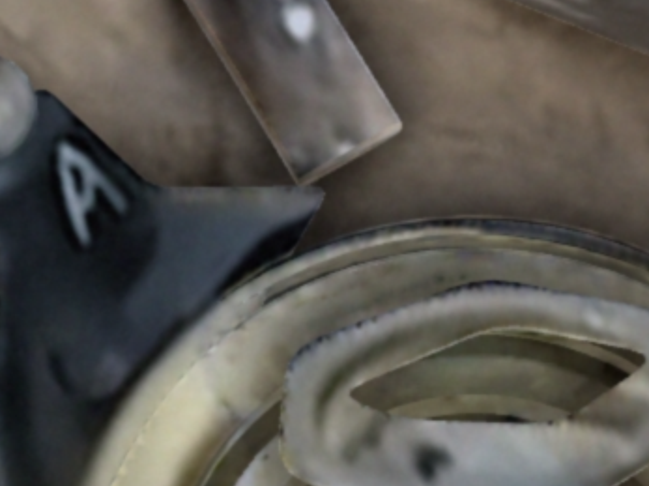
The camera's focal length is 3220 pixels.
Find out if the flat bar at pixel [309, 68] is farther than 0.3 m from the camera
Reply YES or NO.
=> YES
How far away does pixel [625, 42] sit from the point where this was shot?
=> About 0.511 m
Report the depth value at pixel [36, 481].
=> About 0.478 m
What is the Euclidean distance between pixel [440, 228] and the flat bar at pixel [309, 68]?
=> About 0.035 m
